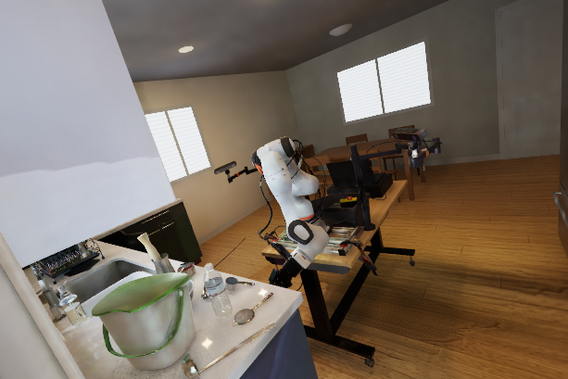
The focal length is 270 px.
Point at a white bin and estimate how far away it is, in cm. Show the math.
Location: (152, 331)
Endpoints: (102, 328), (193, 317)
Span in pixels = sqrt((193 - 102)^2 + (328 - 317)^2) = 92 px
Actual span ≈ 28.2 cm
Depth = focal length * actual span / span in pixels = 270 * 28.2 / 92 = 82.8 cm
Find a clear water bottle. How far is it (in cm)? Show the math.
Location: (220, 309)
Endpoints: (209, 270), (225, 316)
Span in pixels = sqrt((225 - 209)^2 + (316 - 270)^2) = 49 px
Actual span ≈ 17.8 cm
Depth = focal length * actual span / span in pixels = 270 * 17.8 / 49 = 98.1 cm
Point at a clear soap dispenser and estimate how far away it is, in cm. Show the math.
Location: (69, 299)
Endpoints: (59, 286), (82, 324)
Span in pixels = sqrt((82 - 59)^2 + (324 - 286)^2) = 44 px
Actual span ≈ 19.6 cm
Depth = focal length * actual span / span in pixels = 270 * 19.6 / 44 = 120.3 cm
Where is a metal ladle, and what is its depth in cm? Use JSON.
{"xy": [191, 367], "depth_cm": 72.4}
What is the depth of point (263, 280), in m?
2.83
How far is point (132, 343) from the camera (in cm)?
79.3
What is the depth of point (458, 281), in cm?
208.4
